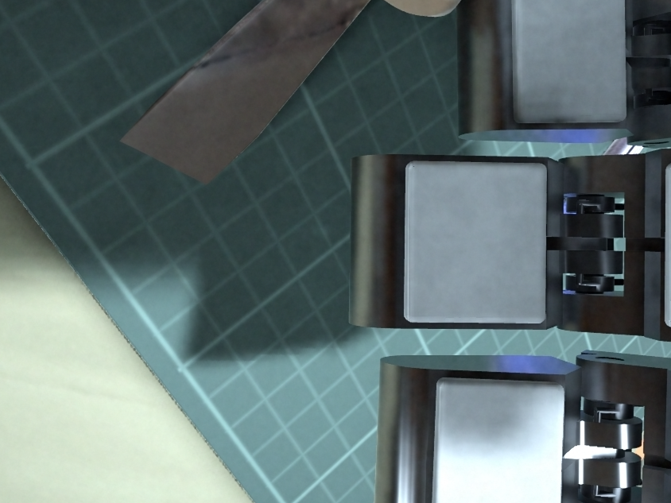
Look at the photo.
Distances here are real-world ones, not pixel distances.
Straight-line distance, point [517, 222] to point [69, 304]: 0.103 m.
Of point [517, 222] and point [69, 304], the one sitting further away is point [69, 304].
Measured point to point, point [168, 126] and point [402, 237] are 0.067 m apart.
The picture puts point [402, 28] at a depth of 0.184 m.
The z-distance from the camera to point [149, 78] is 0.153 m.
